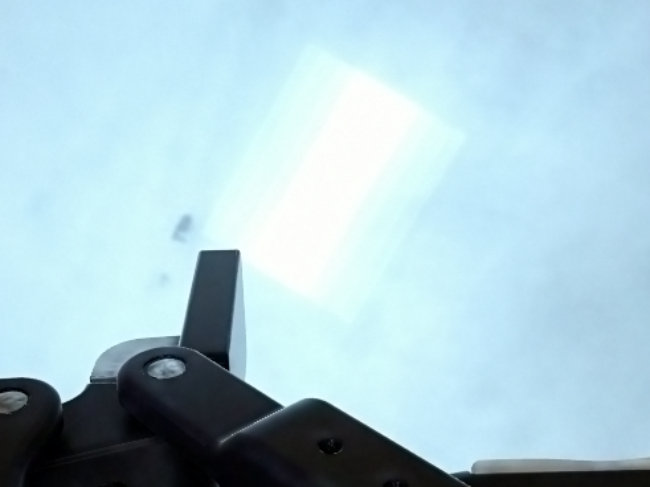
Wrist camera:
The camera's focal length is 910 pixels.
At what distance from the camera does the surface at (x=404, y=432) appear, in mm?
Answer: 267
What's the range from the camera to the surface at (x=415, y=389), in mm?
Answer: 264
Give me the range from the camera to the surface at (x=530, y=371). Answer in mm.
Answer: 259
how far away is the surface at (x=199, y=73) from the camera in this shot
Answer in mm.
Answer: 255
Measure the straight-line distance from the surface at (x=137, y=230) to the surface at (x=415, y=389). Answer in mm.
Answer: 93
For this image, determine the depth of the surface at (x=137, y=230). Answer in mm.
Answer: 266
